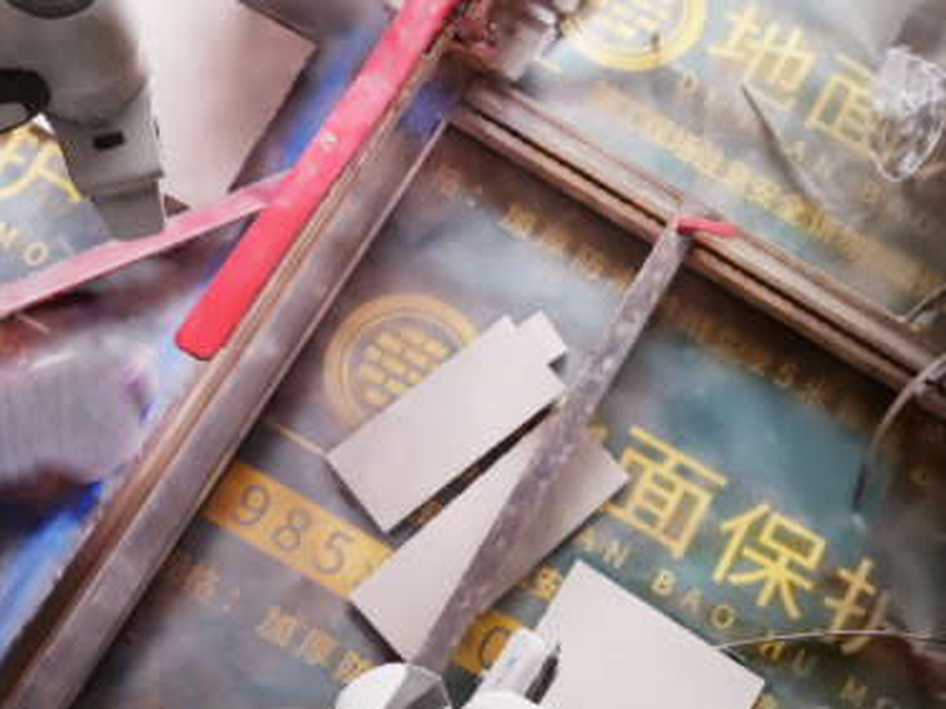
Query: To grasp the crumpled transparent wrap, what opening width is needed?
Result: About 0.3 feet
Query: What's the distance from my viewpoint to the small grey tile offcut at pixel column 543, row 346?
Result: About 4.6 feet
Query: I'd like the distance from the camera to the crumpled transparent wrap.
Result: About 4.9 feet
